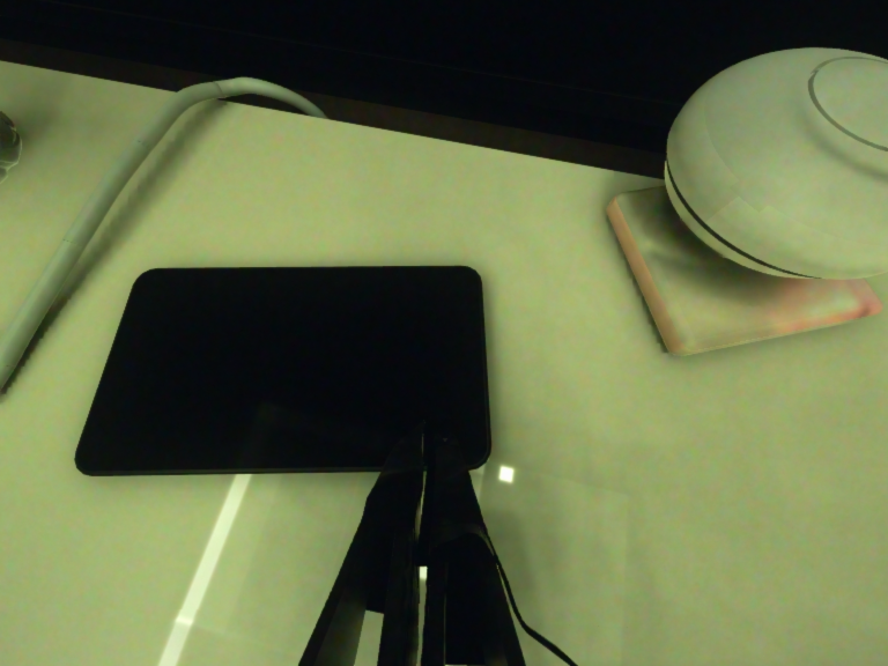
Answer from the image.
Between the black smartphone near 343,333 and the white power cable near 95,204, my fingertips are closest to the black smartphone.
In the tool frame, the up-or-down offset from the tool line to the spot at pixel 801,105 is 87 mm up.
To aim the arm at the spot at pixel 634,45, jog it 100 mm to the right and 128 mm up.
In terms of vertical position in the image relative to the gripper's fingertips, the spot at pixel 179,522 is further down.
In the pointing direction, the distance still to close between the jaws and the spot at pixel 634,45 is 137 mm.
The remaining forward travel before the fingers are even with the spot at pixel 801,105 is 47 mm.
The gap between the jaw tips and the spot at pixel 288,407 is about 64 mm.
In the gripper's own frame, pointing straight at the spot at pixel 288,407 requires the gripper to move down.
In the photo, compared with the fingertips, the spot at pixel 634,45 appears higher.
